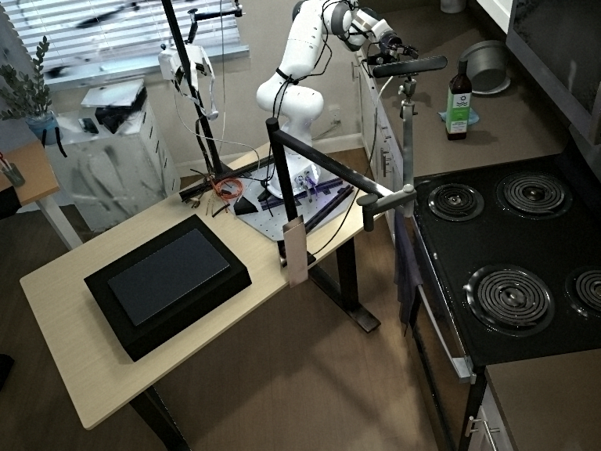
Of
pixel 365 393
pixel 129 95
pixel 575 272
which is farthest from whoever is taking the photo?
pixel 129 95

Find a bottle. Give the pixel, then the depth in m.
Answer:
(460, 112), 1.861 m

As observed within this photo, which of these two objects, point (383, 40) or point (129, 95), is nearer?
point (383, 40)

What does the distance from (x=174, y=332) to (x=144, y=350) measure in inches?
4.09

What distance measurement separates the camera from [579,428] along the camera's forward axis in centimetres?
116.4

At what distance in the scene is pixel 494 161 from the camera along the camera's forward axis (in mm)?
1841

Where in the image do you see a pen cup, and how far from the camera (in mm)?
(8, 171), 2378 mm

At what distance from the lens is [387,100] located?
221.4 centimetres

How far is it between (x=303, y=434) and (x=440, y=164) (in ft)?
4.182

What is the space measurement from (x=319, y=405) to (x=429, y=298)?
81.8 centimetres

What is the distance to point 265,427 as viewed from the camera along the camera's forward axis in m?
2.199

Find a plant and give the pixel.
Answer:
(46, 118)

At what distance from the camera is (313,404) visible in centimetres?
224.4

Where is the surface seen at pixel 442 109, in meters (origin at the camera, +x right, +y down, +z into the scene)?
(0.600, -0.491, 2.113)

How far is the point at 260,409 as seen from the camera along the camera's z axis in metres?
2.260

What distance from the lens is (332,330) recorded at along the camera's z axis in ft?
8.196

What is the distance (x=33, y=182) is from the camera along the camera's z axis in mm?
2461

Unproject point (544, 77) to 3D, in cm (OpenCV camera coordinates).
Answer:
(61.0, -37.1, 125.0)

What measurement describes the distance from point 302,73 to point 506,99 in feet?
3.113
